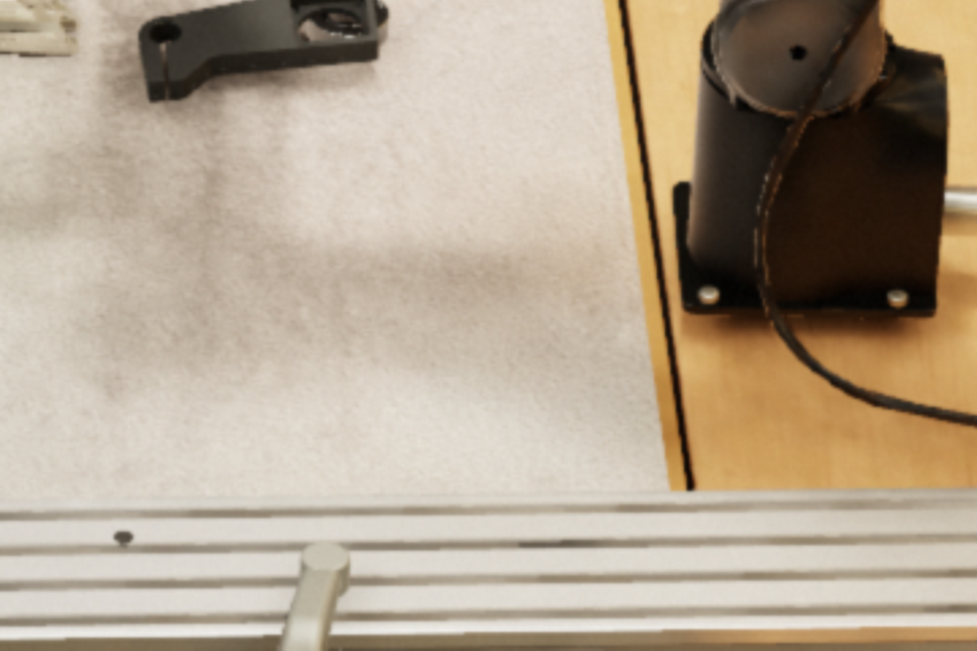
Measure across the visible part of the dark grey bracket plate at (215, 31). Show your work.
Real size ≈ 9.3 cm
Edges: (141, 61), (373, 15)
Size in pixels = sqrt((373 - 141)^2 + (61 - 15)^2) = 237 px
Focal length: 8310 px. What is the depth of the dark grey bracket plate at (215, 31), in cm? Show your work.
Distance = focal length * real size / size in pixels = 8310 * 9.3 / 237 = 326.1 cm
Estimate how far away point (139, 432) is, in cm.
300.7
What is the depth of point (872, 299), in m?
3.075
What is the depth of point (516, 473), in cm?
299.3
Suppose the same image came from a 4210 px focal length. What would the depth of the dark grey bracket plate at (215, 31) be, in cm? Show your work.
Distance = focal length * real size / size in pixels = 4210 * 9.3 / 237 = 165.2 cm
